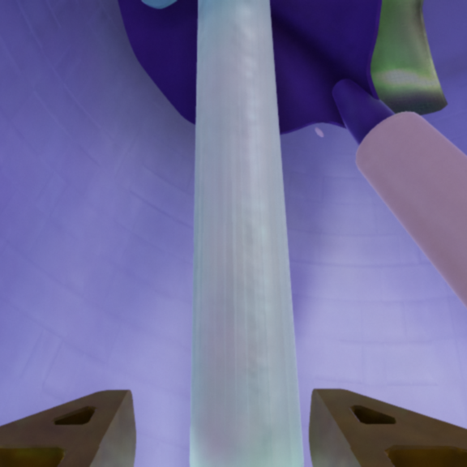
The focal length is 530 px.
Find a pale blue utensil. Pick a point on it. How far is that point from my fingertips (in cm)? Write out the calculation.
Where the fingertips would meet: at (218, 411), depth: about 9.3 cm
Pale blue utensil: at (250, 392), depth: about 10.0 cm
Forward = object depth - fingertip depth = 10.0 - 9.3 = 0.7 cm
Right of the fingertips: about 0.6 cm
Down from the fingertips: about -0.1 cm
Distance = sqrt(forward^2 + right^2 + down^2) = sqrt(0.7^2 + 0.6^2 + (-0.1)^2) = 0.9 cm
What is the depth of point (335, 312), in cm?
15.1
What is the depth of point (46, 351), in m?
0.12
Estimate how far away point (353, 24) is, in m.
0.11
